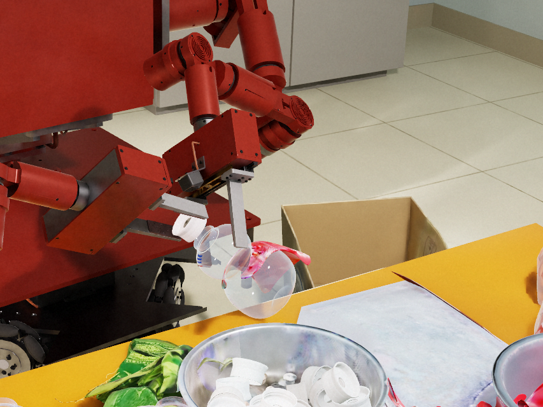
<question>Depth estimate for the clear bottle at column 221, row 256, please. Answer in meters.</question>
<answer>1.40</answer>
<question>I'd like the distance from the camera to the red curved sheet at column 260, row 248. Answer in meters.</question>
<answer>1.44</answer>
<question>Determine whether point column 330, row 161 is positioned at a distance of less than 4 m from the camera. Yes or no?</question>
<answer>yes</answer>
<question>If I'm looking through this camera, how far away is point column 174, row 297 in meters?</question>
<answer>1.91</answer>
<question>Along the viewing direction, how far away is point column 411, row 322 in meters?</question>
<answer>1.53</answer>
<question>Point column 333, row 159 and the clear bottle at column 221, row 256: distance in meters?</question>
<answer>1.52</answer>
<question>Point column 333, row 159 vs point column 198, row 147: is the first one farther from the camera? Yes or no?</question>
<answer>yes</answer>
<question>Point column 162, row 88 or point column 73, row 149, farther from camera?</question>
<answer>point column 73, row 149</answer>
